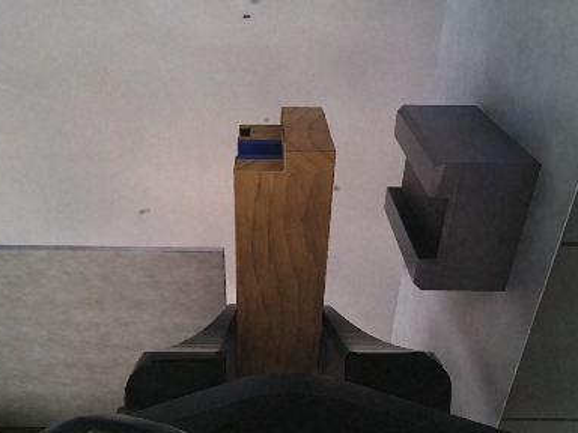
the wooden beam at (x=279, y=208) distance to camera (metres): 0.139
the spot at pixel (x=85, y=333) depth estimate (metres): 0.205
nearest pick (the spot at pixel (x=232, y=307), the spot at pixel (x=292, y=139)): spot at pixel (x=292, y=139)
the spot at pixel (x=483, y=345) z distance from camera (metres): 0.158
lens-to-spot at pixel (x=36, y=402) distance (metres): 0.224
